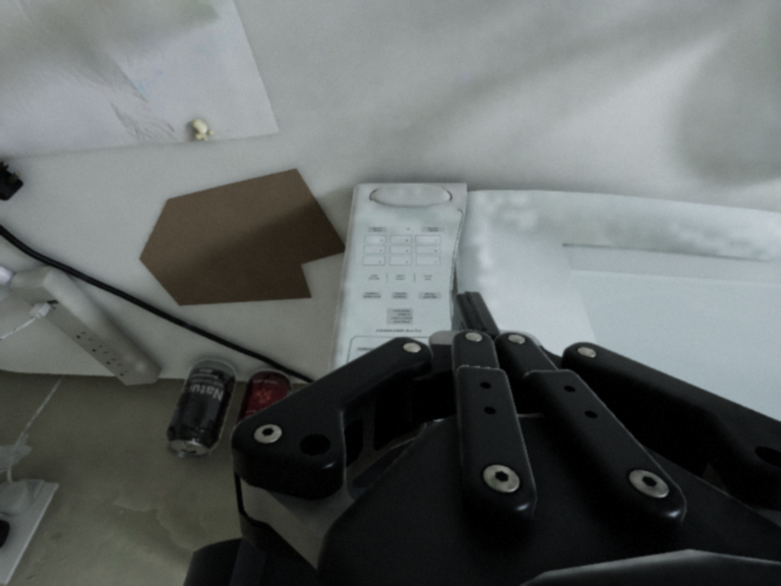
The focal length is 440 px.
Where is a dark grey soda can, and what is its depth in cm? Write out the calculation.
Position in the image: (202, 426)
Opposite edges: (184, 458), (218, 359)
Apparent size = √((218 − 184)² + (458 − 359)²) = 105 px
Real size ≈ 13.2 cm
Depth = focal length × real size / apparent size = 440 × 13.2 / 105 = 55.3 cm
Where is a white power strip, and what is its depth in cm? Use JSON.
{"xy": [50, 300], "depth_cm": 49.4}
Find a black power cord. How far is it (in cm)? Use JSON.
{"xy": [36, 255], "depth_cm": 46.8}
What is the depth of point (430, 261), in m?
0.313
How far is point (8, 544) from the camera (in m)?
0.532
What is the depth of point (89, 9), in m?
0.301
